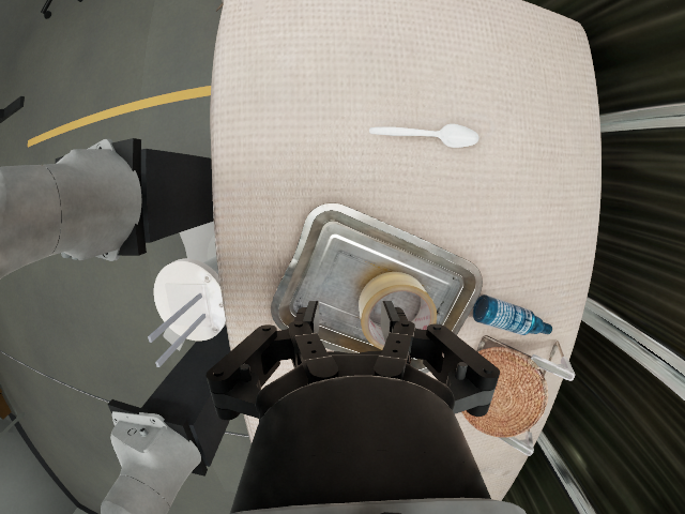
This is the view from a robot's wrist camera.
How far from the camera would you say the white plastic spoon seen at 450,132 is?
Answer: The photo places the white plastic spoon seen at 450,132 at a depth of 34.1 cm.
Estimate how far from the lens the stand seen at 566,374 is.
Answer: The stand seen at 566,374 lies at roughly 30.3 cm from the camera.
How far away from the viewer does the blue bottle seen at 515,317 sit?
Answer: From the viewpoint of this photo, the blue bottle seen at 515,317 is 36.6 cm away.
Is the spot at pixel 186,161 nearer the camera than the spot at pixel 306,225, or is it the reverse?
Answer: Of the spot at pixel 186,161 and the spot at pixel 306,225, the one in front from the camera's view is the spot at pixel 306,225.
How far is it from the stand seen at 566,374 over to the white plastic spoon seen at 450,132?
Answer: The stand seen at 566,374 and the white plastic spoon seen at 450,132 sit about 36.2 cm from each other.
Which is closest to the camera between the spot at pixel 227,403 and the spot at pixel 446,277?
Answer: Of the two, the spot at pixel 227,403 and the spot at pixel 446,277, the one nearest the camera is the spot at pixel 227,403.
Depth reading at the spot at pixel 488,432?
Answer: The spot at pixel 488,432 sits 38.4 cm from the camera.
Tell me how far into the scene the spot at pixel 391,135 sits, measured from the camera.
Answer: From the lens, the spot at pixel 391,135 is about 34.2 cm away.
